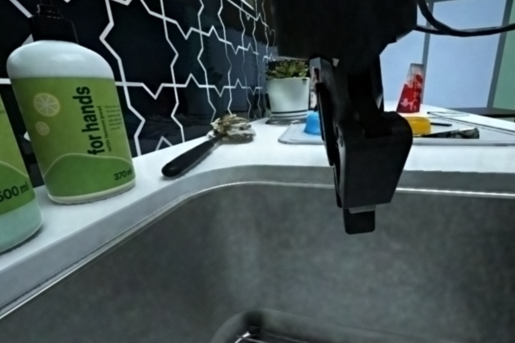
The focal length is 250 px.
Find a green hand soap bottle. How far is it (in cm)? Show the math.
Location: (88, 144)
Endpoints: (49, 39), (102, 198)
Size in pixels = √((102 - 49)² + (198 - 39)²) = 168 px
Physical size ≈ 12.5 cm
Depth = focal length × physical size / size in pixels = 250 × 12.5 / 168 = 18.6 cm
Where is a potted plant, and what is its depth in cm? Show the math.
Location: (283, 106)
Endpoints: (267, 89), (309, 89)
Size in pixels = 309 - 267 = 42 px
Physical size ≈ 11.4 cm
Depth = focal length × physical size / size in pixels = 250 × 11.4 / 42 = 67.9 cm
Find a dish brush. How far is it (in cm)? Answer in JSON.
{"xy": [181, 163], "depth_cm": 27.0}
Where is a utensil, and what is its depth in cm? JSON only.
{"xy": [451, 134], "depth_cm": 38.4}
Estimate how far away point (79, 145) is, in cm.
19.6
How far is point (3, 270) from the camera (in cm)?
13.0
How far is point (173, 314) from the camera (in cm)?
24.5
